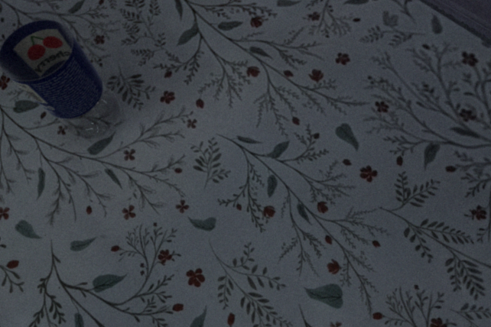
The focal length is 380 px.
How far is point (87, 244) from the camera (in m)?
0.377
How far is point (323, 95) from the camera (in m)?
0.436
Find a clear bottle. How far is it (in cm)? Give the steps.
Position in the image: (40, 53)
Edge pixels: (8, 77), (63, 22)
Size in pixels = sqrt((63 - 8)^2 + (77 - 22)^2) = 78 px
True size ≈ 6.1 cm
Distance from the camera = focal length * true size / size in pixels = 380 * 6.1 / 78 = 29.7 cm
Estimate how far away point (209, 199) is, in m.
0.390
